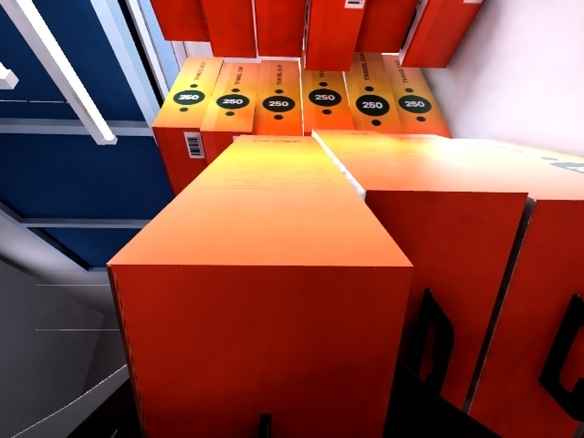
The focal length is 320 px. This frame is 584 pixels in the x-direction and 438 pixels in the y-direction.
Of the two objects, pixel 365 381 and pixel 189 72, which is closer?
pixel 365 381

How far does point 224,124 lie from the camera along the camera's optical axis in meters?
0.351

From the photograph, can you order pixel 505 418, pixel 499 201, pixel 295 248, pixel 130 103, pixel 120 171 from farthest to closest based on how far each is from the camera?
pixel 120 171 → pixel 130 103 → pixel 505 418 → pixel 499 201 → pixel 295 248

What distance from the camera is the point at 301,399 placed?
0.067 m

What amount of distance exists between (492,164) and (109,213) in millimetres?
1893

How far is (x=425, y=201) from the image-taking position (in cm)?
10.2

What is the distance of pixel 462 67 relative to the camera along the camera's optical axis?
340mm

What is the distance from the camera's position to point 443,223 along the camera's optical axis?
0.345 ft

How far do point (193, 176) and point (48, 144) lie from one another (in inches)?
48.56

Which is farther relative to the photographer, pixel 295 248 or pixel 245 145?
pixel 245 145

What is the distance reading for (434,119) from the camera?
14.75 inches

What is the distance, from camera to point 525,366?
0.129 metres

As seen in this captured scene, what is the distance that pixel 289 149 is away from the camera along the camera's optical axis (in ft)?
0.573

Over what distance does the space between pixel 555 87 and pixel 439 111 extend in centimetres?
16.5

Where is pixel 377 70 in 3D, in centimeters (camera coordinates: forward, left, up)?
(41.4, -11.1, 19.2)

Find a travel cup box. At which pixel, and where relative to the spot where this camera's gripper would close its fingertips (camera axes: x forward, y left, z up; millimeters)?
(426, 39), offset (234, -151, 237)

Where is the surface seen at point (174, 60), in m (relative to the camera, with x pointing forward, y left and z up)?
(0.930, 0.342, 0.462)

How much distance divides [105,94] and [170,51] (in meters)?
0.325
